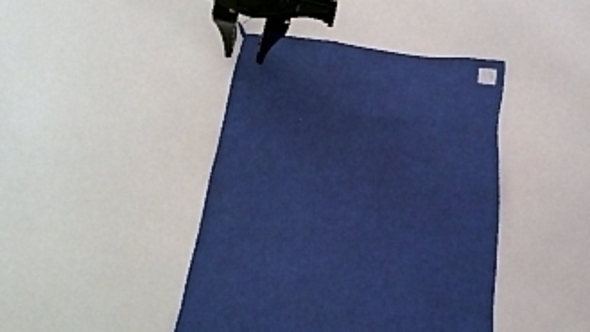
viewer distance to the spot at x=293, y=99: 1.2 m
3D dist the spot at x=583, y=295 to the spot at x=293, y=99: 0.4 m
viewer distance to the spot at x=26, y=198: 1.1 m
